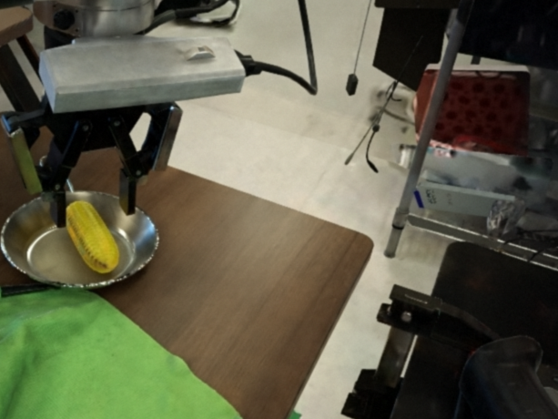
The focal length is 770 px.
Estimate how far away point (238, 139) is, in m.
2.32
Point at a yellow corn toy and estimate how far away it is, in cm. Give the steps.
Position in the image: (90, 242)
Opposite edges: (76, 246), (107, 227)
Apparent size = sqrt((107 - 76)**2 + (246 - 227)**2) = 36 px
Actual size ~ 3.1 cm
Depth = focal length * actual size / apparent size = 770 * 3.1 / 36 = 66.3 cm
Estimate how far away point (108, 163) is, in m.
0.82
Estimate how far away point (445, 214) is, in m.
2.10
